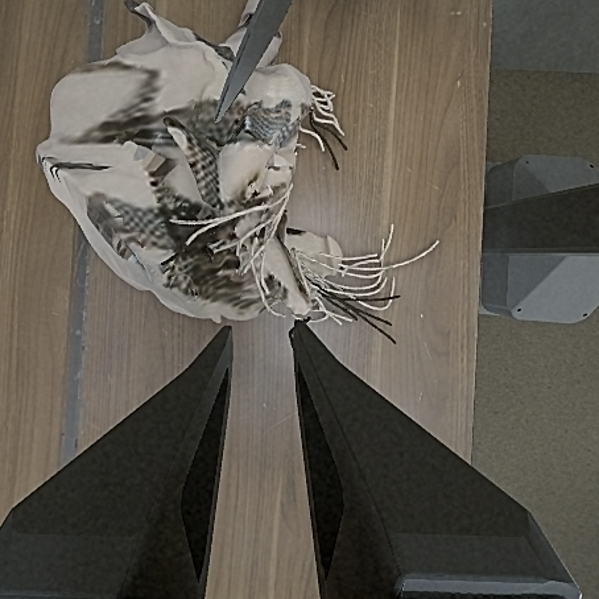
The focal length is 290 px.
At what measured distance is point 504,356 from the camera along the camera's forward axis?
139.9 cm

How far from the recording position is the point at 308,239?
0.336 metres

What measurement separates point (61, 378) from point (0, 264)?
0.155m

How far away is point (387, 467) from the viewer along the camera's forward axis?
0.167ft

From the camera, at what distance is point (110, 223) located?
213 millimetres

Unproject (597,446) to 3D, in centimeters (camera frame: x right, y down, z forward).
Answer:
(112.0, 49.8, 151.7)

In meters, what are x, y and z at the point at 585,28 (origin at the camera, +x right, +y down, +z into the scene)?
(0.943, -0.953, 0.979)

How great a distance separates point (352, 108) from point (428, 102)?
3.48 inches

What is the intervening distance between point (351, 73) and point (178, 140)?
9.71 inches

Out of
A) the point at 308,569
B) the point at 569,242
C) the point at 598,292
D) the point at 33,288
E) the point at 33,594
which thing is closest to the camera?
the point at 33,594

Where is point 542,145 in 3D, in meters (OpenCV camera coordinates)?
(0.961, -0.681, 1.259)

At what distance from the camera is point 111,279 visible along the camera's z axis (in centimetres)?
31.6

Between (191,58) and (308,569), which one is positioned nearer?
(191,58)

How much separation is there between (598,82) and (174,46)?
5.998 ft

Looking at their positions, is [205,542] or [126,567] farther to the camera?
[205,542]

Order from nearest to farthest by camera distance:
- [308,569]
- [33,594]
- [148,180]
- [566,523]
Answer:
[33,594]
[148,180]
[308,569]
[566,523]

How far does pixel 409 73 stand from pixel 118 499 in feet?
1.439

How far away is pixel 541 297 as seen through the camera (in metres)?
0.933

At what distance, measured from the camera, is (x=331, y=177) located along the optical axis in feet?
1.086

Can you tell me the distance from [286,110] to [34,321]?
371 mm

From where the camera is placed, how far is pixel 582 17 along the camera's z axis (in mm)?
932

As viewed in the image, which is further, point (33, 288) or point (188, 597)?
point (33, 288)

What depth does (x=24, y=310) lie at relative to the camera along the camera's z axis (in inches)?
12.15
